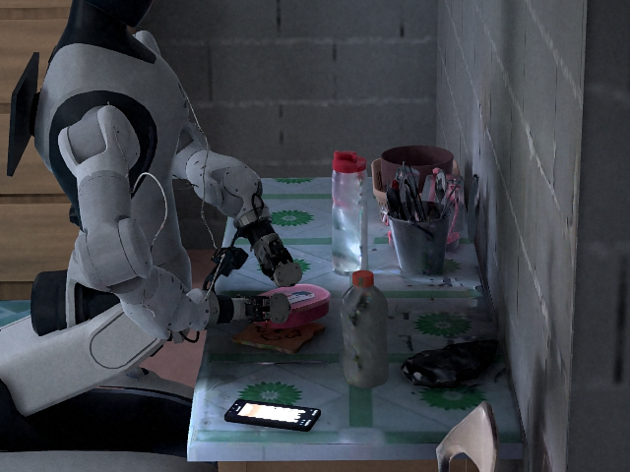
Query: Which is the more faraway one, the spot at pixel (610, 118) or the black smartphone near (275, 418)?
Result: The black smartphone near (275, 418)
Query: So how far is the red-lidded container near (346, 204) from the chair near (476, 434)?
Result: 0.97 metres
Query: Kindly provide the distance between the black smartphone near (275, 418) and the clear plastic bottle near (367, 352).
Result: 0.22 metres
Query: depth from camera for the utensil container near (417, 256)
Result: 3.49 metres
